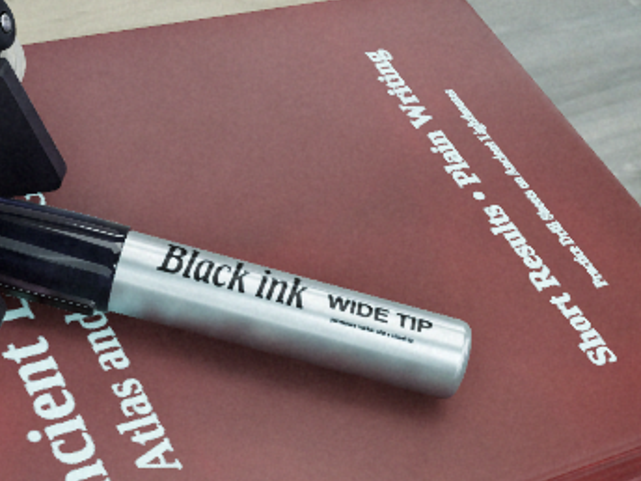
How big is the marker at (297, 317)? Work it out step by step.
Actual size ≈ 8.8 cm
Opposite edges: (117, 269), (467, 363)
Apparent size = √((467 - 117)² + (363 - 269)²) = 362 px
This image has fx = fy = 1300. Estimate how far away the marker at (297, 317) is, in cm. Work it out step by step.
Depth = focal length · actual size / apparent size = 1300 · 8.8 / 362 = 31.6 cm
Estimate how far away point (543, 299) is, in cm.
36.5
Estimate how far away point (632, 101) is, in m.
1.993
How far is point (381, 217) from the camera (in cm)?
37.2
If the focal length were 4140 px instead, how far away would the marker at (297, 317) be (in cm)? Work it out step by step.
Depth = focal length · actual size / apparent size = 4140 · 8.8 / 362 = 100.6 cm
